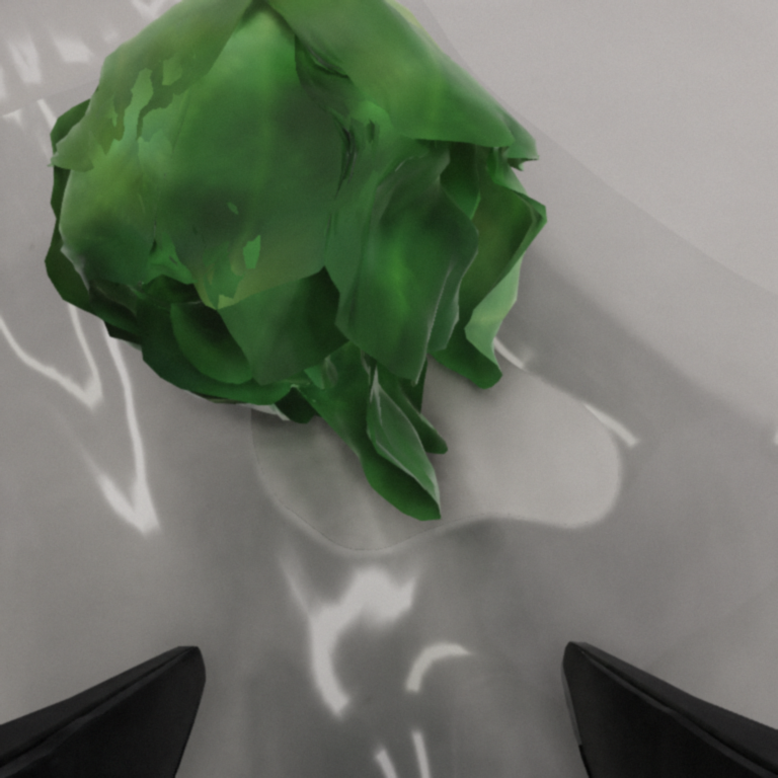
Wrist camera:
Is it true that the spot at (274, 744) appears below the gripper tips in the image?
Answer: Yes
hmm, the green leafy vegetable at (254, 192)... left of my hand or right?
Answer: Left
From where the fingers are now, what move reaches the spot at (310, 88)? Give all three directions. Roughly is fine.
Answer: 2 cm left, 11 cm up and 5 cm forward
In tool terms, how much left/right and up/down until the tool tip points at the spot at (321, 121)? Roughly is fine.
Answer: 1 cm left and 10 cm up
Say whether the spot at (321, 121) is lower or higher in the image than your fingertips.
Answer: Higher
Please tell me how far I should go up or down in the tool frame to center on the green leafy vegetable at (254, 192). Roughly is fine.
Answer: 9 cm up
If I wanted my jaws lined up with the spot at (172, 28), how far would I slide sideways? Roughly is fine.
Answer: 5 cm left
